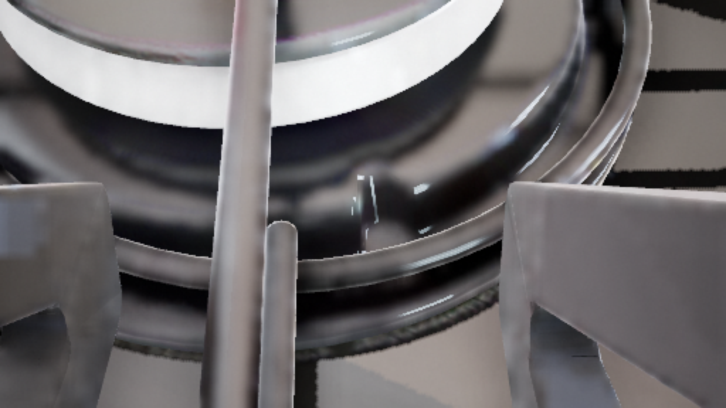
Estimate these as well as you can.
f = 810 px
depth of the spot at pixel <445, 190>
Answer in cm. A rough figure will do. 12 centimeters
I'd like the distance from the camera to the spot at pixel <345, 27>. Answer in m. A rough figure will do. 0.11 meters
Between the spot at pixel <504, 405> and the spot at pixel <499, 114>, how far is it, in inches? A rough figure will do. 2 inches
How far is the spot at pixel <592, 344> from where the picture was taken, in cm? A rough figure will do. 7 centimeters
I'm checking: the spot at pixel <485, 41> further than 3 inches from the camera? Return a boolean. true
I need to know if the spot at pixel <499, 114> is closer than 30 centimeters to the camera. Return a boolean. true
